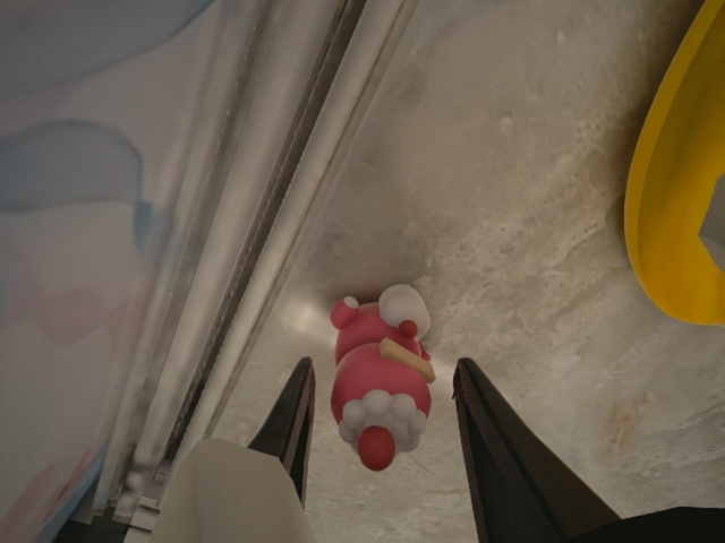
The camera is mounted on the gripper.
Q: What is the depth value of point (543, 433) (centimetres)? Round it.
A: The camera is 17 centimeters from point (543, 433).
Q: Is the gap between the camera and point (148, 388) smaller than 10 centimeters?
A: No.
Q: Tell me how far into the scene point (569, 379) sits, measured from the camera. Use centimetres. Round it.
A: The depth is 16 centimeters.
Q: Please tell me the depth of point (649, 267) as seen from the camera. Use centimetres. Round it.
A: About 11 centimeters.
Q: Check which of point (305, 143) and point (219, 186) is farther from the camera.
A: Point (305, 143), I'd say.
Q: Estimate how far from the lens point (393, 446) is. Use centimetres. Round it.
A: Maybe 9 centimeters.
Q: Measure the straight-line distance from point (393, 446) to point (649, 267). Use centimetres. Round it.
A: I'd say 11 centimeters.
